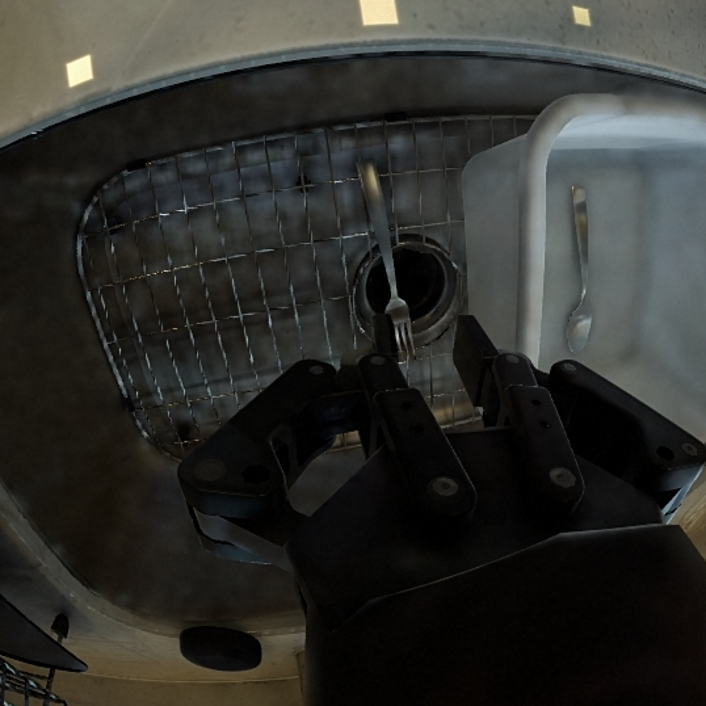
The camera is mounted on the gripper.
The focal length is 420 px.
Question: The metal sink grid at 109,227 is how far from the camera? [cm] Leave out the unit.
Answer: 33.2

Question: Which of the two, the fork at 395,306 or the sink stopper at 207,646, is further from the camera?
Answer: fork

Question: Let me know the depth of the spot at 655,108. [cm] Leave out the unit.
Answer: 18.9

